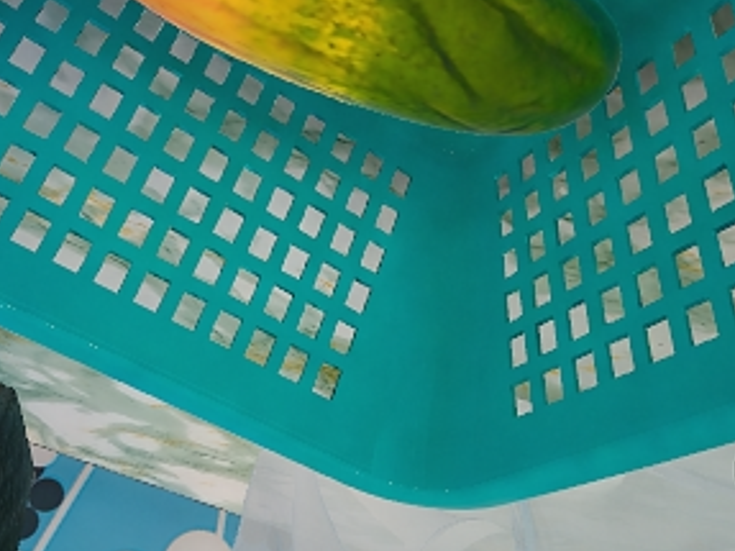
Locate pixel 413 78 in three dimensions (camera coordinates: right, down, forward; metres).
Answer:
(0.010, -0.042, 0.172)

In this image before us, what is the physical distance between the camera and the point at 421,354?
23.1cm

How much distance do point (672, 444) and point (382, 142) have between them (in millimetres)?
125

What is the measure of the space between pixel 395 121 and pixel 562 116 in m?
0.074

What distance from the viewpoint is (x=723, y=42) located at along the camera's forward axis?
18.2cm

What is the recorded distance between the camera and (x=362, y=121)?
9.64 inches

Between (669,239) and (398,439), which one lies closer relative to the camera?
(669,239)

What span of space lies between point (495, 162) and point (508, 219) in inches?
1.55

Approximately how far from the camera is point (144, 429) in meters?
0.490

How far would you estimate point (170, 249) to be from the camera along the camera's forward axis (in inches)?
13.19

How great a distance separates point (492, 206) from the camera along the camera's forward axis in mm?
239

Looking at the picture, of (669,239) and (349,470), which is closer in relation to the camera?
(669,239)

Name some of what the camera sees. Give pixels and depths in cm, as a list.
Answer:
- teal plastic basket (439, 326): 23.4 cm

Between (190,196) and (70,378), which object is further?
(70,378)

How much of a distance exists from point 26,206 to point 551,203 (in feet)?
0.438

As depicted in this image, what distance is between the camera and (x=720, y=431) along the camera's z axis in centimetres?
16.0

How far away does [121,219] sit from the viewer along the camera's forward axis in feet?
0.659

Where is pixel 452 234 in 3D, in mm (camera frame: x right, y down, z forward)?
(26, -12, 245)
